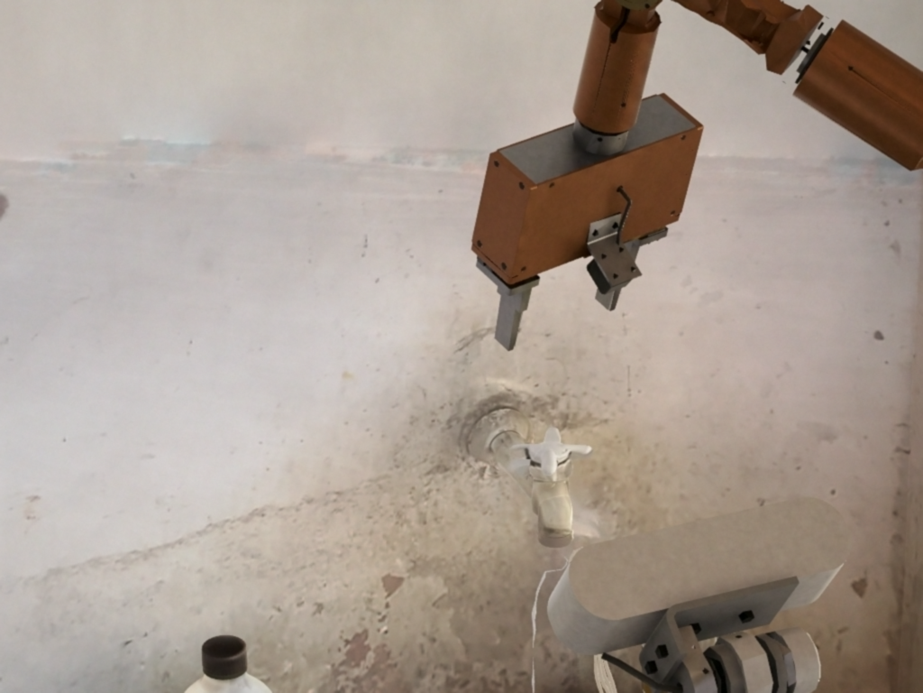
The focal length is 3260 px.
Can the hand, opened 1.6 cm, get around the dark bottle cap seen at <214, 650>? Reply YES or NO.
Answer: NO
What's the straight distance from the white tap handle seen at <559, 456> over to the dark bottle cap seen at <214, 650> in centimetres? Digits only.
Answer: 28
